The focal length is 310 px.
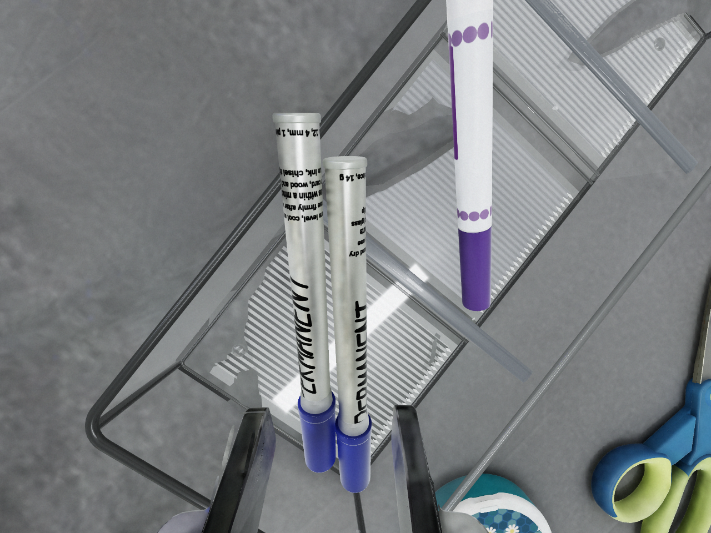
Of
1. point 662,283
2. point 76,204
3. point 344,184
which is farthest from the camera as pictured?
point 662,283

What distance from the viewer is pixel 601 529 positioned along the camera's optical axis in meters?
0.202

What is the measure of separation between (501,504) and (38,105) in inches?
11.78

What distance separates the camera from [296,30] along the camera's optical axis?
0.152 meters

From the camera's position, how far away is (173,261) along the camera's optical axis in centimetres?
15.3

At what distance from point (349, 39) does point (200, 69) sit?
0.074 m

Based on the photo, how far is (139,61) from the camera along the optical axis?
0.145 metres

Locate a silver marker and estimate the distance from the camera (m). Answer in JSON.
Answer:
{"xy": [306, 248], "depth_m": 0.103}

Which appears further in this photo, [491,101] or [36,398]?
[36,398]

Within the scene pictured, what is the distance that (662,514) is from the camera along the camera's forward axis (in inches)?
7.55

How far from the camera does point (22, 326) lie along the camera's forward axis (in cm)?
14.6

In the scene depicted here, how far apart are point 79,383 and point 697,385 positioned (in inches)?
13.76

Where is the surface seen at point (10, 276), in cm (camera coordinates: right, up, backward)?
(-16.2, -0.5, -14.7)

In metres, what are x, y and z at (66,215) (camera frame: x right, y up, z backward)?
(-0.136, 0.024, -0.148)

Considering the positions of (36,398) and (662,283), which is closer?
(36,398)

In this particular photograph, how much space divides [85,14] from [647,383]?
14.26 inches

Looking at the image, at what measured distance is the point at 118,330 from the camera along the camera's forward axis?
155mm

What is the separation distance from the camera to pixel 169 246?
0.154 meters
